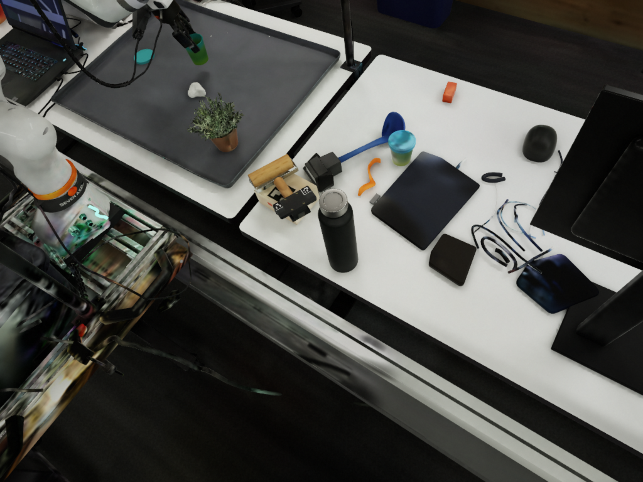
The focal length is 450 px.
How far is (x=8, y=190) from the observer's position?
7.904 feet

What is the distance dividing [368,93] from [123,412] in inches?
59.08

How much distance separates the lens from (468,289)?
103.3cm

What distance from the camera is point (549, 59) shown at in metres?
2.373

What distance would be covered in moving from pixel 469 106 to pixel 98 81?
3.382 feet

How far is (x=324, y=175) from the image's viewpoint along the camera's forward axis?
3.901ft

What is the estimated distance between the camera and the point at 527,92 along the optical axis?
2.282 m

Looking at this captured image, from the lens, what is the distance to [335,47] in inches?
58.65

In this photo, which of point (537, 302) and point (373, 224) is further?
point (373, 224)

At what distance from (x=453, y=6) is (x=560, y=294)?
2.297 metres

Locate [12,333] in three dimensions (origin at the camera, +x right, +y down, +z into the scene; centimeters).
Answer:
(-68.7, 20.6, 99.2)

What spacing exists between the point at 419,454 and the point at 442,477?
0.099 metres

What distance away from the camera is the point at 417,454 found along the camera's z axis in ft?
5.074

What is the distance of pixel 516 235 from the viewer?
3.554 feet

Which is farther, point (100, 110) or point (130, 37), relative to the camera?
point (130, 37)

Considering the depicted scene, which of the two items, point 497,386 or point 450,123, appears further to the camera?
point 497,386

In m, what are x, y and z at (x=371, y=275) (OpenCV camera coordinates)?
(0.121, 0.084, 1.080)

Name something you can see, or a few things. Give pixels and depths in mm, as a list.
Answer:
- green plant [218, 128]: 1218 mm
- black mouse [538, 139]: 1163 mm
- black tablet [416, 198]: 1160 mm
- green cup [199, 58]: 1439 mm
